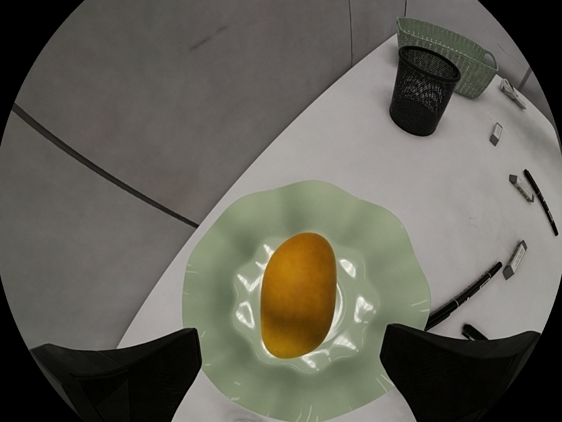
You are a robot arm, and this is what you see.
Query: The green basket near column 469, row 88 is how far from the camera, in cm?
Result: 19.6 centimetres
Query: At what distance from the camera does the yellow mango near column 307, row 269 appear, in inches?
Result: 5.7 inches
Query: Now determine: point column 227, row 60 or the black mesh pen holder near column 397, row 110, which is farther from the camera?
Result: The black mesh pen holder near column 397, row 110
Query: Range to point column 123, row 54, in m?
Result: 0.075 metres
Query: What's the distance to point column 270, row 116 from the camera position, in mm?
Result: 237 millimetres
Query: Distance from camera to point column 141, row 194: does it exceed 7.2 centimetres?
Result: Yes
